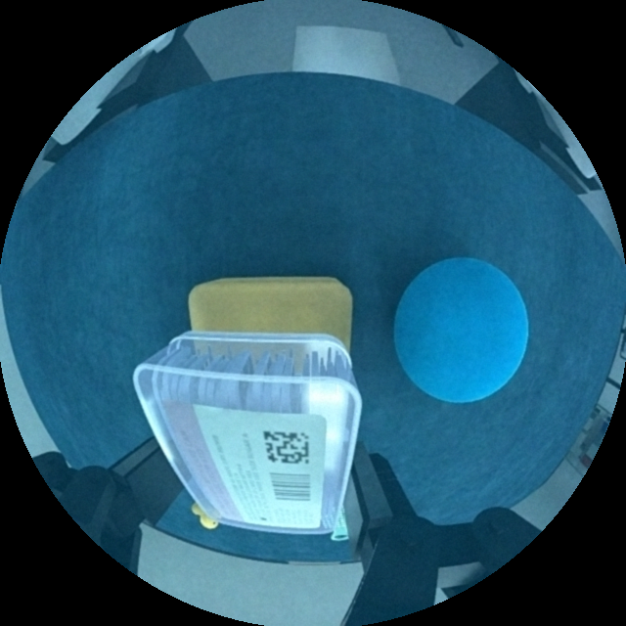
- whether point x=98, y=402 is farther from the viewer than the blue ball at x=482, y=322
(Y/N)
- Y
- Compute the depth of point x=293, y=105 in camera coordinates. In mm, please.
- 84 mm
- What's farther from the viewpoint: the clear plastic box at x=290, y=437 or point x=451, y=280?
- point x=451, y=280
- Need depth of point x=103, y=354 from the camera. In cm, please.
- 12.3 cm
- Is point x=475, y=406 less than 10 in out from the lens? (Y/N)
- Y
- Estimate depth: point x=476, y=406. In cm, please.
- 13.2 cm
